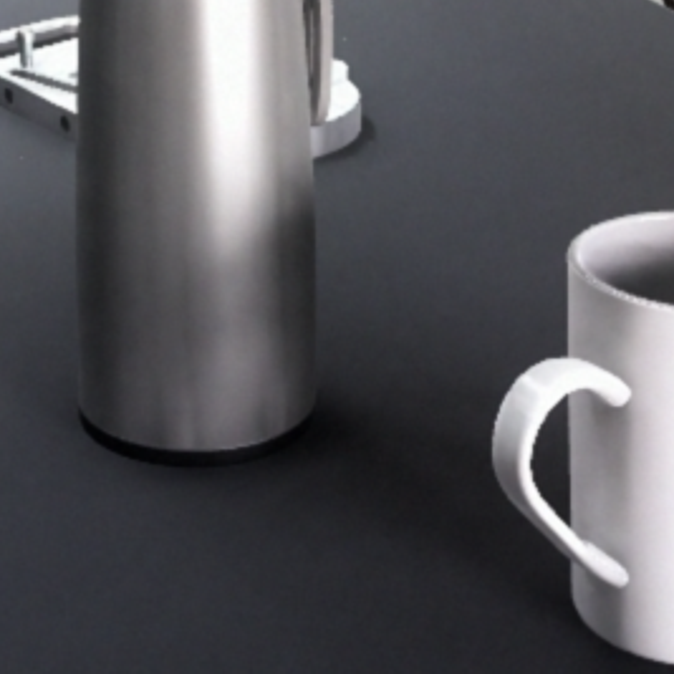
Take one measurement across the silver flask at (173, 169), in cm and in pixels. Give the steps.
True size ≈ 8.9 cm
Edge pixels: (76, 169), (313, 169)
Size in pixels = 313 − 76 = 237 px
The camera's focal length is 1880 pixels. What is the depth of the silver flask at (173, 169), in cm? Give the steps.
Distance = focal length × true size ÷ size in pixels = 1880 × 8.9 ÷ 237 = 70.6 cm
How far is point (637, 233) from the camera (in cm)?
61.7
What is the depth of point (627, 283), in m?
0.621
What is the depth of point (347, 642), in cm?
60.8
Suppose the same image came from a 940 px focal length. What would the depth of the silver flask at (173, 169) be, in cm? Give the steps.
Distance = focal length × true size ÷ size in pixels = 940 × 8.9 ÷ 237 = 35.3 cm
